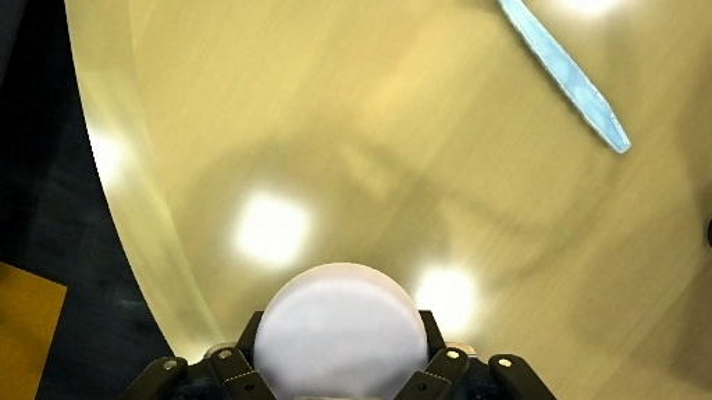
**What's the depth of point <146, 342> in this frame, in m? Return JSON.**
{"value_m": 0.825}

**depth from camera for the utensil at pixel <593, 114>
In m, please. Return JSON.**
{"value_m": 0.188}

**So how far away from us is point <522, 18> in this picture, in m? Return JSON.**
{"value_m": 0.180}

